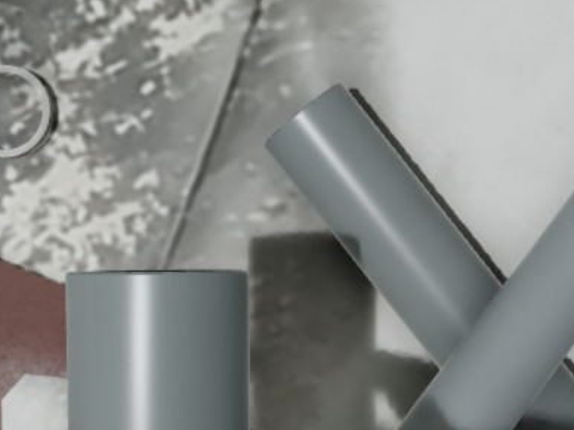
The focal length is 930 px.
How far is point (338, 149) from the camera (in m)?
0.241
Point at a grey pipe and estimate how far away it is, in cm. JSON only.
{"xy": [355, 209], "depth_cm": 24.3}
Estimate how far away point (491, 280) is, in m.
0.244
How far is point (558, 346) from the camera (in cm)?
22.0
